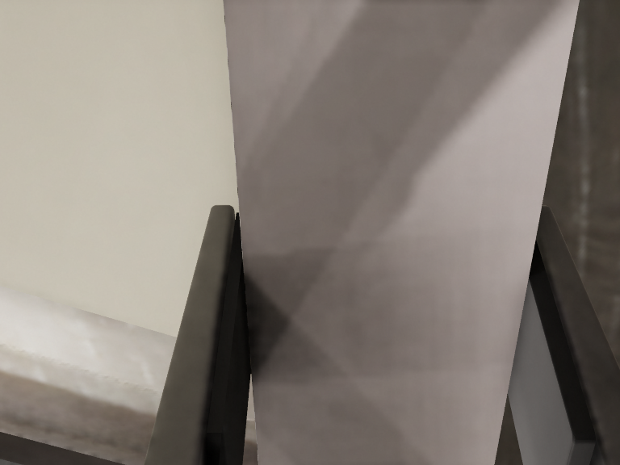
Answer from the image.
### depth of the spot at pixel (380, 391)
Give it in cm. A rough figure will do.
16

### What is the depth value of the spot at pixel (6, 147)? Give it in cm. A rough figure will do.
21

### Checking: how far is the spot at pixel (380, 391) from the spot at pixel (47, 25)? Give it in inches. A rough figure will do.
4

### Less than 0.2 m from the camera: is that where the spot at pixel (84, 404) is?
no

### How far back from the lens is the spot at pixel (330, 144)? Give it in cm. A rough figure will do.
13

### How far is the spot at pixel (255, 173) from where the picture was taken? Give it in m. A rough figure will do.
0.14

